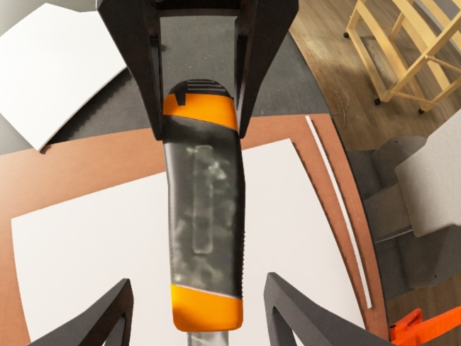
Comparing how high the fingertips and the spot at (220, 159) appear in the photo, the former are lower.
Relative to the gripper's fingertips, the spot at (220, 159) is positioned 1.2 centimeters to the right, 4.1 centimeters up and 4.6 centimeters forward.
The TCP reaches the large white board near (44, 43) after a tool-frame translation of 23.0 centimeters to the left, 15.3 centimeters up and 29.6 centimeters forward.
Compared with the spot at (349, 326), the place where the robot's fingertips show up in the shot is higher.
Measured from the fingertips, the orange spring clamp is 25.5 centimeters away.
